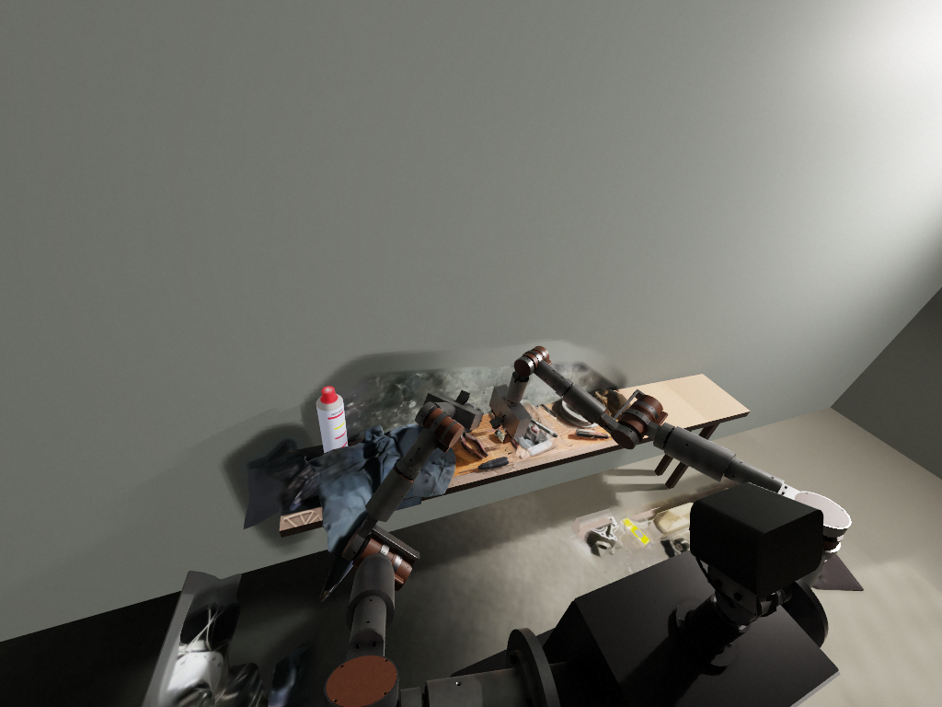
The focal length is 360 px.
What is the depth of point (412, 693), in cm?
44.3
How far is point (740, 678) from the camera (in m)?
0.439
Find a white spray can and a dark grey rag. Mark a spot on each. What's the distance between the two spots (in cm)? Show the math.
White spray can: pixel (335, 437), depth ≈ 100.5 cm
Dark grey rag: pixel (282, 481), depth ≈ 96.4 cm
Difference in the image plane ≈ 16.4 cm
Depth difference = 100.5 - 96.4 = 4.1 cm
Total distance = √(difference in the image plane² + depth difference²) = √(16.4² + 4.1²) = 16.9 cm
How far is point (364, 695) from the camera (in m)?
0.406
